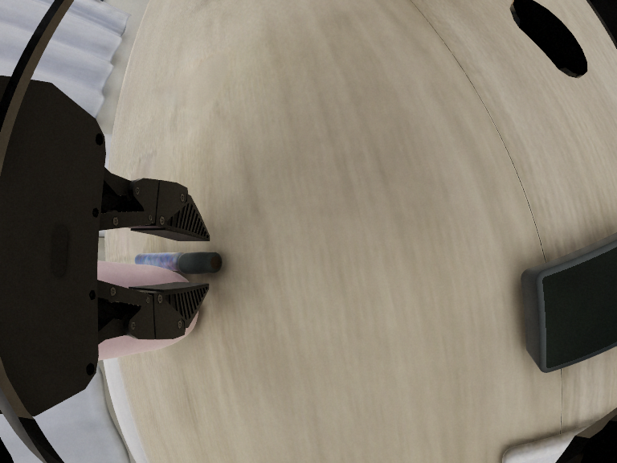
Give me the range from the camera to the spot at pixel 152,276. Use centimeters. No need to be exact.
18
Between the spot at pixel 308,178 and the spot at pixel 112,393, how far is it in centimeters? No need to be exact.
46
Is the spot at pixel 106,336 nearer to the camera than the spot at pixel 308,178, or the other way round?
spot at pixel 106,336
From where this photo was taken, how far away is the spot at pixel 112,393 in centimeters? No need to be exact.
33
